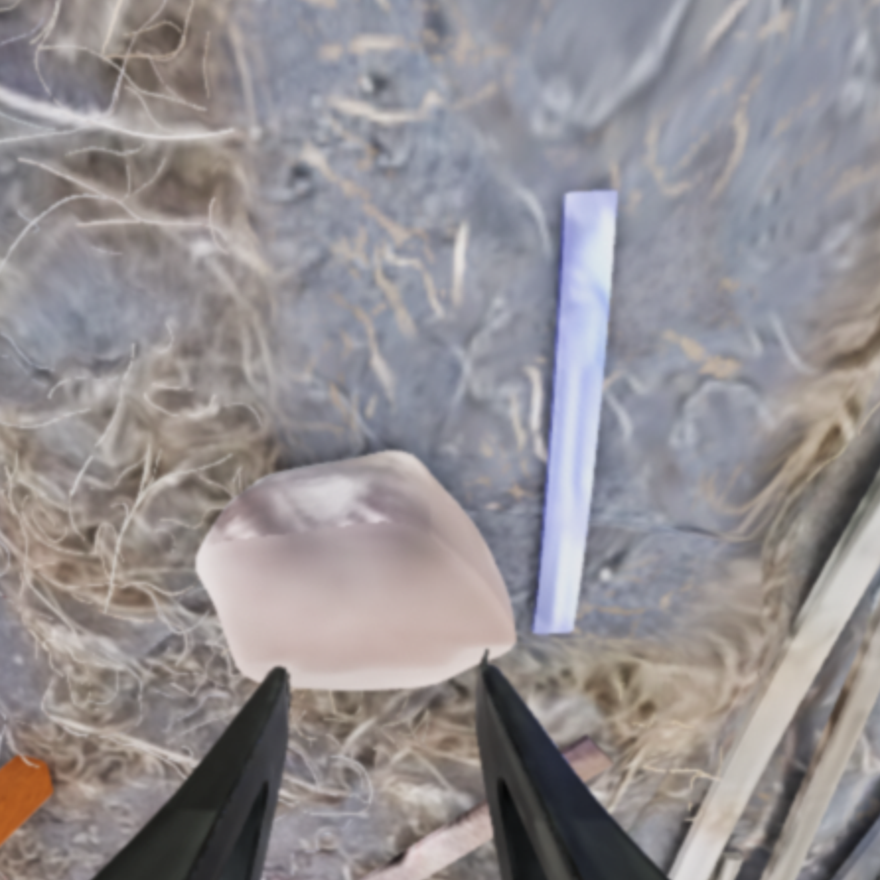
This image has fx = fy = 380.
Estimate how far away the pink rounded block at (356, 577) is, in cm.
20.2
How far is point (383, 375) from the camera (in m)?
0.222
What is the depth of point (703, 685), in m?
0.258
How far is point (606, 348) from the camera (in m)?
0.219
